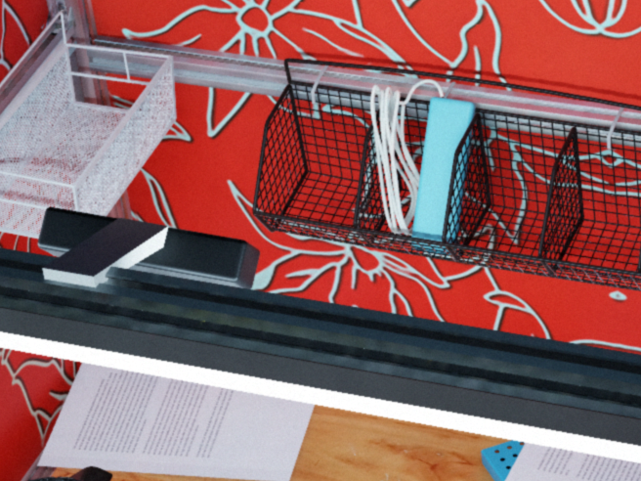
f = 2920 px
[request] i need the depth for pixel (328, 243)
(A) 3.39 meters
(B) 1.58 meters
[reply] A
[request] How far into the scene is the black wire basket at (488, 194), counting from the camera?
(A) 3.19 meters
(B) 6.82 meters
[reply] A
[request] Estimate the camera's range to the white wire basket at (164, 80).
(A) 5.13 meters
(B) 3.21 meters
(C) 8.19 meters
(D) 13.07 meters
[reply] B
